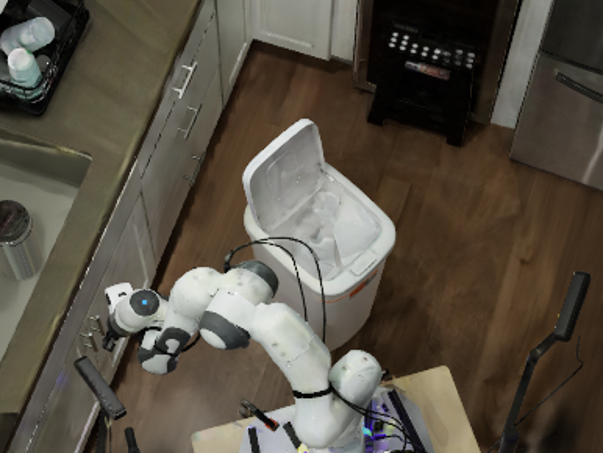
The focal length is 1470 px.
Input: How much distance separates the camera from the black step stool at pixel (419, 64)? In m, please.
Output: 4.61 m
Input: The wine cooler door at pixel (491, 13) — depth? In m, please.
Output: 4.33 m
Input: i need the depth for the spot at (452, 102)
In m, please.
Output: 4.71 m
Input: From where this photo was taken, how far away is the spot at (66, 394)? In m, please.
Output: 3.96 m
